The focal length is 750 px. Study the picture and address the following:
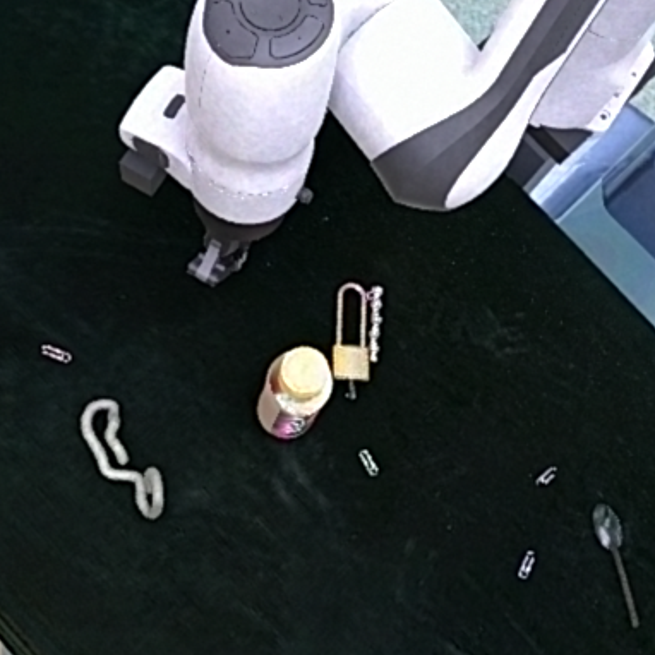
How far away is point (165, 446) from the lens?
735mm

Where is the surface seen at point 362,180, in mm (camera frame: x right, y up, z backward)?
(41, 163, -860)

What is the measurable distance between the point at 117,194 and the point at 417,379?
0.370 meters

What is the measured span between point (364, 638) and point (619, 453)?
13.58 inches

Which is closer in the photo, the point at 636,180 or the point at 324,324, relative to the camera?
the point at 324,324

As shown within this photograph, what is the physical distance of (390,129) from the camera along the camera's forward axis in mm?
468

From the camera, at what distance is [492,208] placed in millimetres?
877

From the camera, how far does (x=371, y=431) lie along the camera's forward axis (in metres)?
0.773

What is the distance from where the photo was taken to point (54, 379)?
0.738m

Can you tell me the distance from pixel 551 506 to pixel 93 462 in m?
0.468

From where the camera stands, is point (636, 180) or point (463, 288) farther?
point (636, 180)

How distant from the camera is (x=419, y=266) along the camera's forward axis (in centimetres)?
83.9

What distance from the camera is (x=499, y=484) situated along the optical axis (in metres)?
0.778

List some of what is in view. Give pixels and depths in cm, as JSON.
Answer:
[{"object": "bent cord", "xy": [155, 487], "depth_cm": 68.1}, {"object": "padlock", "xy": [354, 366], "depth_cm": 77.7}]

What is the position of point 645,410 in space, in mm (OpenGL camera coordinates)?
(359, -94, -831)

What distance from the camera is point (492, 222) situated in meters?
0.872

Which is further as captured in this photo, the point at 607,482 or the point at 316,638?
the point at 607,482

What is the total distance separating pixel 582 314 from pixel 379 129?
47.4 cm
